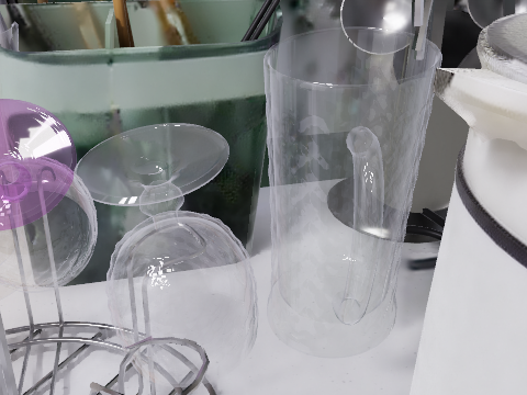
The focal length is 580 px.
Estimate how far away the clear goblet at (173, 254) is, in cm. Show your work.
Actual span ≈ 4.9 cm
Opposite edges: (109, 268), (240, 241)
Span in the image = √((240 − 109)² + (268 − 241)²) = 134 px
Depth = focal length × actual span ÷ span in the image = 580 × 4.9 ÷ 134 = 21.2 cm
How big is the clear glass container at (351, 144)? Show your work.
Actual span ≈ 15.9 cm
Opposite edges: (300, 352), (358, 26)
Span in the image = √((358 − 300)² + (352 − 26)²) = 331 px
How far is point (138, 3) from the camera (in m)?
0.301
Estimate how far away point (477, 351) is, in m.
0.170
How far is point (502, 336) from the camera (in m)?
0.158
